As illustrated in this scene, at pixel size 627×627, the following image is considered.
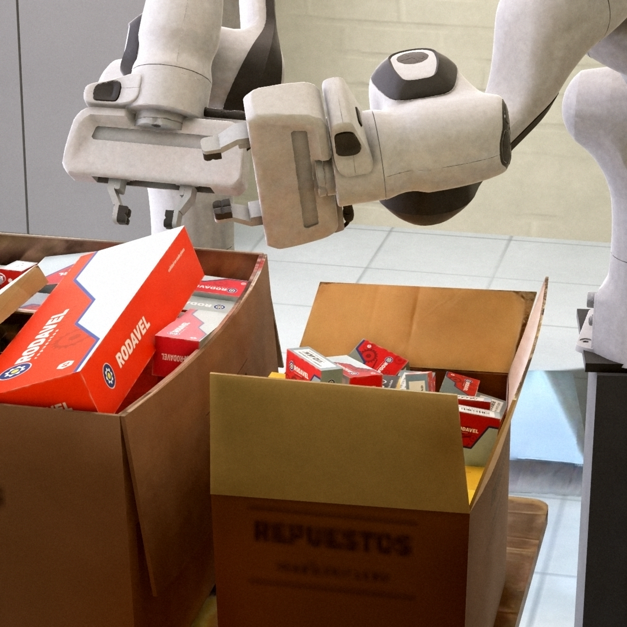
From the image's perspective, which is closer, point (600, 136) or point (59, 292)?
point (59, 292)

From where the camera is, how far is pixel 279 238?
81.38 inches

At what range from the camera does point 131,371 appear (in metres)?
1.942

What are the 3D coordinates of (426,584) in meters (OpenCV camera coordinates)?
(0.099, 0.237, 1.817)

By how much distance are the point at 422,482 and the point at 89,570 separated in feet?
1.099

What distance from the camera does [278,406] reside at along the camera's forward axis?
178.1 cm

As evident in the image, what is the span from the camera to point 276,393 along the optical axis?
1776 millimetres

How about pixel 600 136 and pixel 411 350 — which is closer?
pixel 411 350

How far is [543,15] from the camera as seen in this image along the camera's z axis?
2170 millimetres

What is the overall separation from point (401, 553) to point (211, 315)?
0.407 meters

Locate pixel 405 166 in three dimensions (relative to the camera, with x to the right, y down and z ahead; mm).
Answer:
(88, -141, 1980)

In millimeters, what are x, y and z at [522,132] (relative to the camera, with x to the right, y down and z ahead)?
(221, -192, 2193)

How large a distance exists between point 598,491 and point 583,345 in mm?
198

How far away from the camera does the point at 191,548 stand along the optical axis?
1.984m

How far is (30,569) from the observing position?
1.914 metres

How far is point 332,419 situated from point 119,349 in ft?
0.842

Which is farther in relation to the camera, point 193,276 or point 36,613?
point 193,276

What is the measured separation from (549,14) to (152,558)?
72.0 centimetres

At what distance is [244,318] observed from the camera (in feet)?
6.998

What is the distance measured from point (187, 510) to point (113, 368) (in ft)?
0.541

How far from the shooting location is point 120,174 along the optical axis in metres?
2.219

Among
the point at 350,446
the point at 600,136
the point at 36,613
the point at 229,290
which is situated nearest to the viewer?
the point at 350,446

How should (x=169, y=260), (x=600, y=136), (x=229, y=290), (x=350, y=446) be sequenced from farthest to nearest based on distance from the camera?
(x=600, y=136)
(x=229, y=290)
(x=169, y=260)
(x=350, y=446)
